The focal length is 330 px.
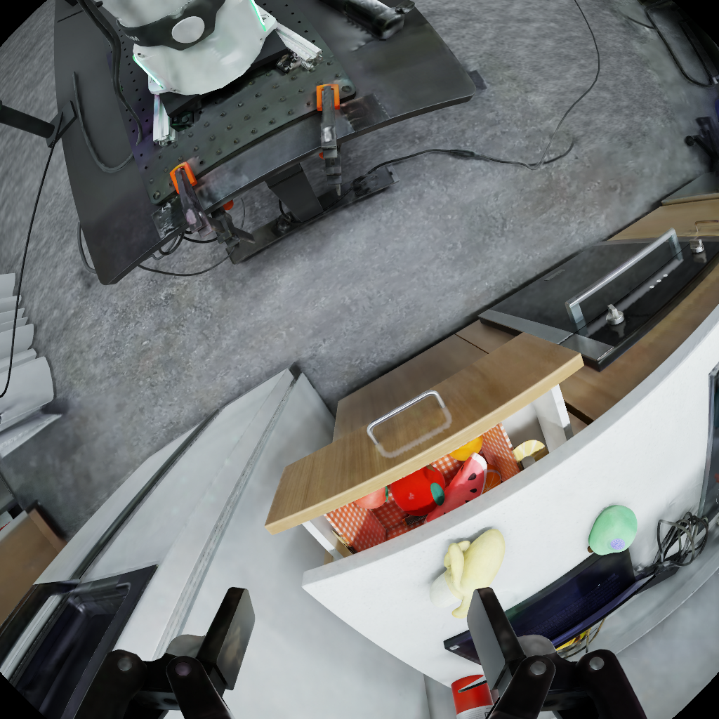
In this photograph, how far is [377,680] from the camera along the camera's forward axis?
1.400ft

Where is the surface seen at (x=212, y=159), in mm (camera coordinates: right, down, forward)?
(-184, -250, 330)

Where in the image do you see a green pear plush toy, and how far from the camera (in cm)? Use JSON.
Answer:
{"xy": [623, 523], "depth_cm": 30.2}

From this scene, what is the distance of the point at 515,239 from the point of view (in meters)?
1.090

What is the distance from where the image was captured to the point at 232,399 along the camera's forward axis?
48.39 inches

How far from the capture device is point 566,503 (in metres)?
0.338

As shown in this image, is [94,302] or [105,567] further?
[94,302]

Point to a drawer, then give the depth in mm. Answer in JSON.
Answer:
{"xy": [469, 409], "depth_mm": 376}

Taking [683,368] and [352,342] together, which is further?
[352,342]

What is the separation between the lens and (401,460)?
0.362m

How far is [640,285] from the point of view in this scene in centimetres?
51.8

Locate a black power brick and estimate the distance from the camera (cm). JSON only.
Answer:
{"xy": [659, 568], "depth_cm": 36.7}

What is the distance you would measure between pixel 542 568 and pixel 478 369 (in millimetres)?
326

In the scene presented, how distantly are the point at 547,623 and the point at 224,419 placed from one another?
927 mm

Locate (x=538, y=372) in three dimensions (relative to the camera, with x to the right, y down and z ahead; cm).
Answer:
(21.4, 1.6, 35.4)

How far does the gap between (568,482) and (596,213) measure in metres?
1.303

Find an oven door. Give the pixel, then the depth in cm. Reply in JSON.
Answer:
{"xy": [598, 271], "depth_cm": 71.9}

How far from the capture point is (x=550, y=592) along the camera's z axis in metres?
0.366

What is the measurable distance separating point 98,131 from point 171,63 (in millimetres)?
236

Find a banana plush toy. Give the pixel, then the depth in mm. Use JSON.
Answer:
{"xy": [466, 562], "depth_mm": 315}

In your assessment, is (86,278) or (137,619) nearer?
(137,619)

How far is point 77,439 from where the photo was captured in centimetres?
128.6
